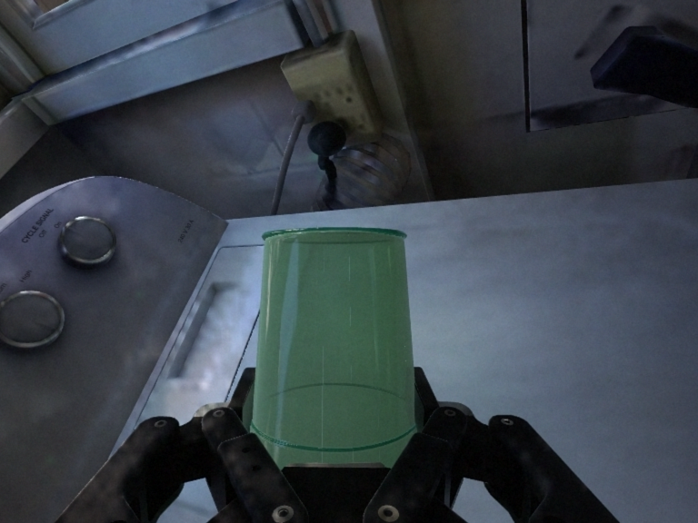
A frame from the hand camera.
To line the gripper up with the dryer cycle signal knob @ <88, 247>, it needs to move 0.24 m to the left.
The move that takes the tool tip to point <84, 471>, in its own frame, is 0.22 m to the left, 0.16 m down and 0.13 m forward.
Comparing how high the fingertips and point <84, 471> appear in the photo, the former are higher.
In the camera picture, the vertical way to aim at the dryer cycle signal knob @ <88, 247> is up.
